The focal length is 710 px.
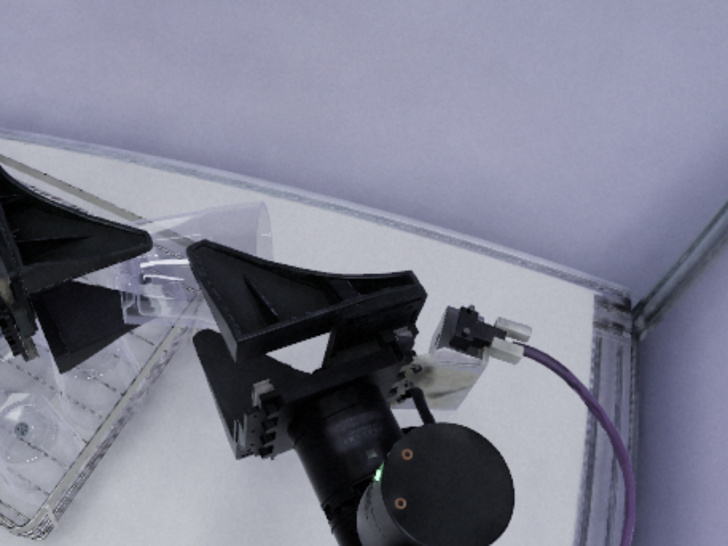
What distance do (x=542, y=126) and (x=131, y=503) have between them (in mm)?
552

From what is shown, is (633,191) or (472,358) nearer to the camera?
(472,358)

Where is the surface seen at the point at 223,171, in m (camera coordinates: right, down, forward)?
(-0.170, -0.128, 0.865)

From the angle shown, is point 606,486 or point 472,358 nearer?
point 472,358

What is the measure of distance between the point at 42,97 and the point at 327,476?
685 mm

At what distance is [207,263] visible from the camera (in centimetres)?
37.1

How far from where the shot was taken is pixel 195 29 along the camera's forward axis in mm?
706

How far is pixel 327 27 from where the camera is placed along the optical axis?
682mm

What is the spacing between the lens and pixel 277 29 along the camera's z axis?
69.2cm

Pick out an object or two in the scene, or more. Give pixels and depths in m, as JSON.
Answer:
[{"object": "wire dish rack", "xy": [35, 521], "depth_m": 0.471}]

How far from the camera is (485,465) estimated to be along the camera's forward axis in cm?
28.3

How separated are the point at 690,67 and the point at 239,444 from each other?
1.758 ft

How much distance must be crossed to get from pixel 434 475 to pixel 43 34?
699mm

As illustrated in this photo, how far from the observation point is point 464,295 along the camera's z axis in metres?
0.80

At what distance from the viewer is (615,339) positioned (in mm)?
822

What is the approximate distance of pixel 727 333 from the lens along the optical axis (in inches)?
27.26

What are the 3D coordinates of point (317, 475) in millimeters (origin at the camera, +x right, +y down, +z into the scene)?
(-23, 103, 352)

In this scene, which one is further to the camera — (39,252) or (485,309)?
(485,309)
